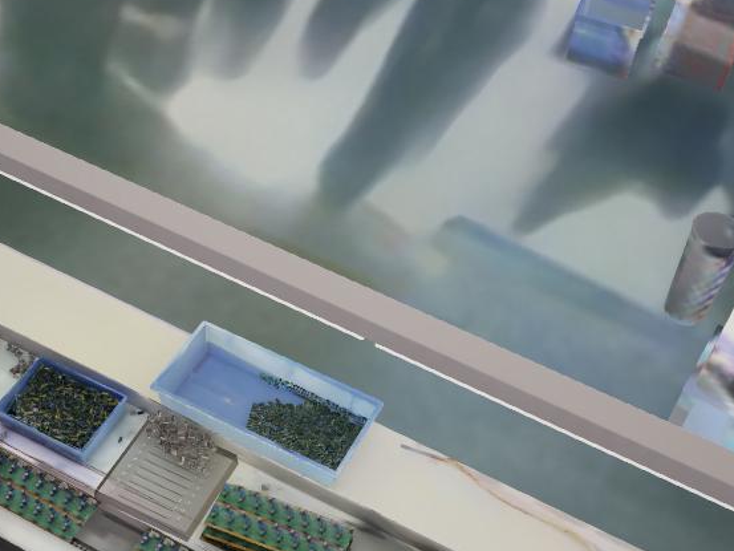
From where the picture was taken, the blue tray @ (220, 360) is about 2.44 meters away.
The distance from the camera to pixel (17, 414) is 2.14 meters.
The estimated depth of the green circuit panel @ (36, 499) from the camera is 2.05 meters.
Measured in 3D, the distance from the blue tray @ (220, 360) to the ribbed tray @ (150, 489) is 0.44 meters.
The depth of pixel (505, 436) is 3.19 meters.
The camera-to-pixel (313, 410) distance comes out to 2.38 meters.
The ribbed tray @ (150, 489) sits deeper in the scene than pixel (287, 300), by 0.57 meters.
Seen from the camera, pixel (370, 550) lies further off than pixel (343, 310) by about 0.60 meters.
